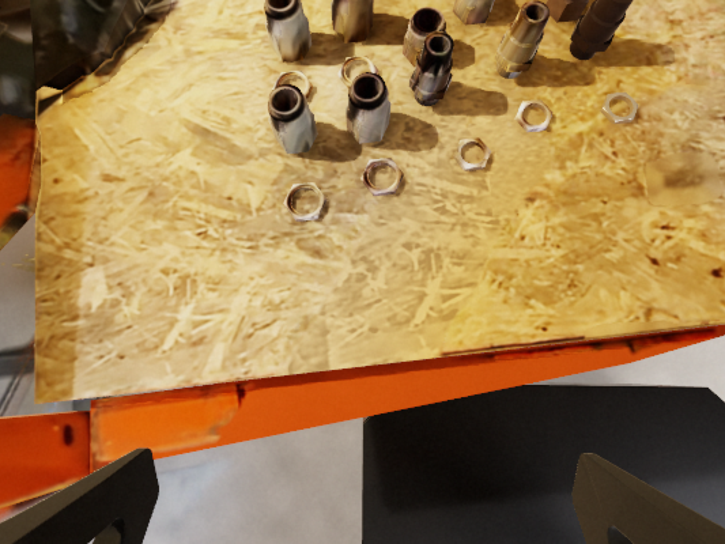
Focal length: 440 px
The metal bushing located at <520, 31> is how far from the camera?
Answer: Depth: 278 mm.
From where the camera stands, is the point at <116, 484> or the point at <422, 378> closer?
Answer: The point at <116, 484> is the nearer one.
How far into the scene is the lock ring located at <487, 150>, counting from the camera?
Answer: Close to 302 mm.
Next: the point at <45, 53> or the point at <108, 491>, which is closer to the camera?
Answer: It's the point at <108, 491>.
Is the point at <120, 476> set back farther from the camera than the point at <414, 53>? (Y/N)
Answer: N
